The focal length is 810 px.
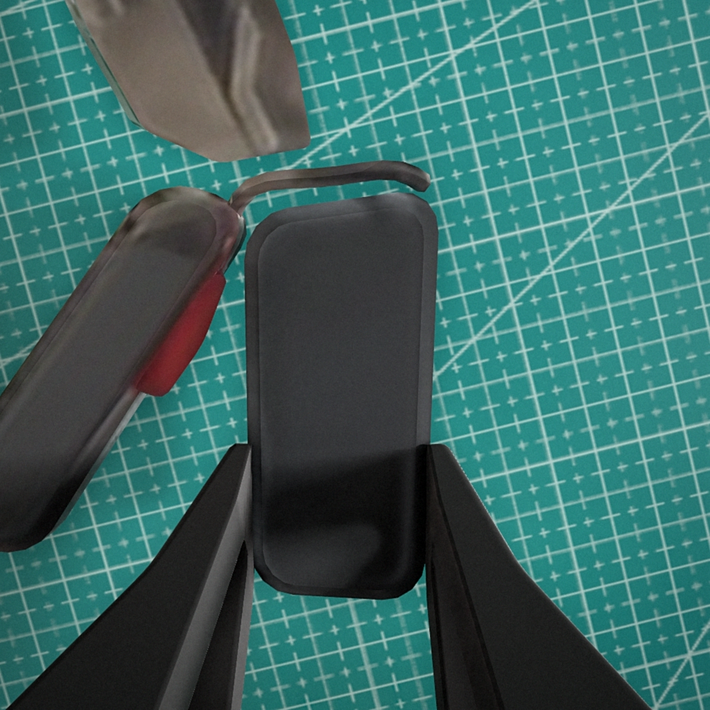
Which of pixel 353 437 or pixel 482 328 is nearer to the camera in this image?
pixel 353 437

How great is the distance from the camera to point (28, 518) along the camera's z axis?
5.16 inches

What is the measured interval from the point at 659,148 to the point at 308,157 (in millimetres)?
74

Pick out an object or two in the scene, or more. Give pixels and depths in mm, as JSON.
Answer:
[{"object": "black car keys", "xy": [367, 519], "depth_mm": 127}]

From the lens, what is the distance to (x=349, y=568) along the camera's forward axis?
0.421 feet

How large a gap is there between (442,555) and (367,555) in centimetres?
2.1

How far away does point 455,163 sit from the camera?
170 millimetres

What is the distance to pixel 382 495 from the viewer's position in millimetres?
127

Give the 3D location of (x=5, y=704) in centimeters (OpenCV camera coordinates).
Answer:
(-7.8, 7.8, 18.0)

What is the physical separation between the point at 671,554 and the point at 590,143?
0.09m

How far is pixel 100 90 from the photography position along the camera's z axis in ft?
0.56

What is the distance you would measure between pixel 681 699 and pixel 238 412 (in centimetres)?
11.7

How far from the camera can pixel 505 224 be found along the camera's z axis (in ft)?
0.56

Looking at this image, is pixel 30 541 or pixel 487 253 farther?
pixel 487 253

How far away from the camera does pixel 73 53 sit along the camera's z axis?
0.554 feet

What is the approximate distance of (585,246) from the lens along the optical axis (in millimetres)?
172

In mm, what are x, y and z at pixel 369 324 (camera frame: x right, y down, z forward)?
(2, -5, 124)
